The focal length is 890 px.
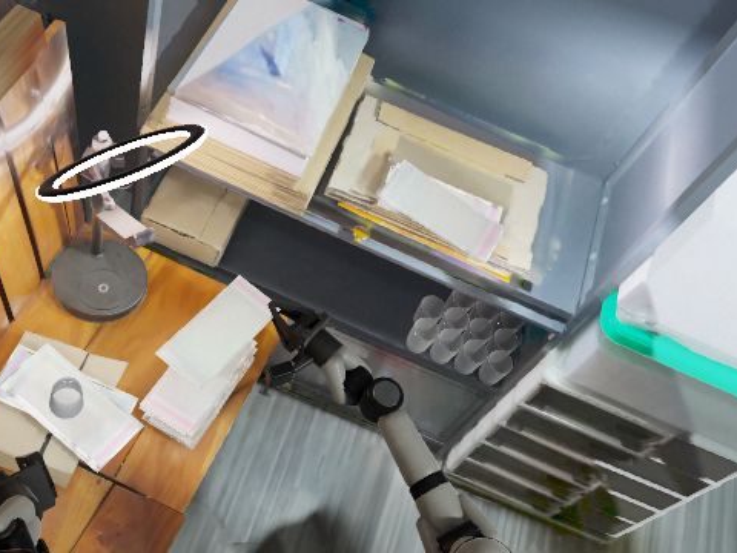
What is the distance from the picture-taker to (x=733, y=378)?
1.399 metres

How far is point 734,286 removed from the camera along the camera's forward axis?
126.9cm

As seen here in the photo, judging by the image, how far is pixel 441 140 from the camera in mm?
1554

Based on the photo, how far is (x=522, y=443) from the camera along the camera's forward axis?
5.961ft

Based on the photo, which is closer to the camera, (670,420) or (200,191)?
(670,420)

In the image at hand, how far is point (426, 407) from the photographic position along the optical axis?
1906mm

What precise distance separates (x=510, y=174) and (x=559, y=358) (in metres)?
0.348

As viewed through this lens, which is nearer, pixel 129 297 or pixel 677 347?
pixel 677 347

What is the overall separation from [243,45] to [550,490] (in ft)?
3.795

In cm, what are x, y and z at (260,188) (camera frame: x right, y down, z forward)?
(-17.3, -14.1, 142.6)

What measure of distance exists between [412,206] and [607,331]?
1.202 ft

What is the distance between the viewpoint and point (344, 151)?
149.4cm

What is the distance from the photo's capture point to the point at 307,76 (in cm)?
139.7

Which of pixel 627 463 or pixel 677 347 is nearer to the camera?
pixel 677 347

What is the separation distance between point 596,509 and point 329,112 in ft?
3.634

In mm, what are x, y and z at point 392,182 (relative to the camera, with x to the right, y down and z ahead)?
(39, -154, 1456)

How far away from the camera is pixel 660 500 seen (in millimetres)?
1834
